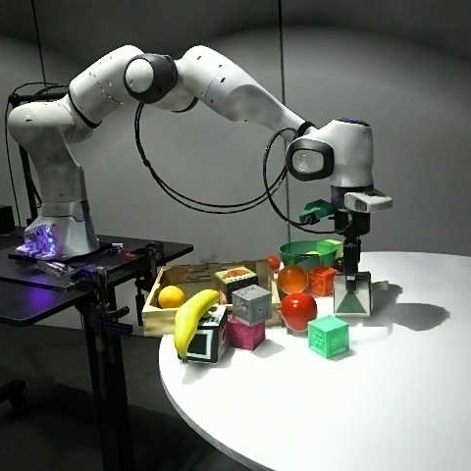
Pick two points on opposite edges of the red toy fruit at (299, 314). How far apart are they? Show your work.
True span ≈ 7.8 cm
Endpoints: (299, 292), (299, 331)
Span in the image = 331 − 292 = 39 px
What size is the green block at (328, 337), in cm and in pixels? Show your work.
True span ≈ 7.5 cm
Endpoints: (308, 337), (349, 337)
Span in the image = 349 − 308 = 41 px
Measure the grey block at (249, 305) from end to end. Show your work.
True span ≈ 7.4 cm
Endpoints: (232, 305), (271, 305)
Span in the image = 271 − 232 = 39 px
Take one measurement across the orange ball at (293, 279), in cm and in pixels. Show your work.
True span ≈ 7.1 cm
Endpoints: (277, 279), (307, 279)
Span in the image = 307 − 277 = 30 px
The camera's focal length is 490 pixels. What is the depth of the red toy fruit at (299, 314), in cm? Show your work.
Distance = focal length × true span / span in the image = 490 × 7.8 / 39 = 98.0 cm
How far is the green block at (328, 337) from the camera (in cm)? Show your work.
Distance = focal length × true span / span in the image = 490 × 7.5 / 41 = 89.6 cm
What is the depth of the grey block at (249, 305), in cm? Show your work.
Distance = focal length × true span / span in the image = 490 × 7.4 / 39 = 93.0 cm
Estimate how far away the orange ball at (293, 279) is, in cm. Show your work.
Distance = focal length × true span / span in the image = 490 × 7.1 / 30 = 116.0 cm
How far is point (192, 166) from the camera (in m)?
2.312
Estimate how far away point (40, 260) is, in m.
1.262
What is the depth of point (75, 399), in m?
2.100
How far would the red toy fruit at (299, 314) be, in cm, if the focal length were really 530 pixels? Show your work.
Distance = focal length × true span / span in the image = 530 × 7.8 / 39 = 106.0 cm
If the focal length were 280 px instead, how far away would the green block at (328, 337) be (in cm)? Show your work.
Distance = focal length × true span / span in the image = 280 × 7.5 / 41 = 51.2 cm
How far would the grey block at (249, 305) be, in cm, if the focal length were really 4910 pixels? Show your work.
Distance = focal length × true span / span in the image = 4910 × 7.4 / 39 = 931.6 cm
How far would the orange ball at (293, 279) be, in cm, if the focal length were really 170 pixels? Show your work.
Distance = focal length × true span / span in the image = 170 × 7.1 / 30 = 40.2 cm
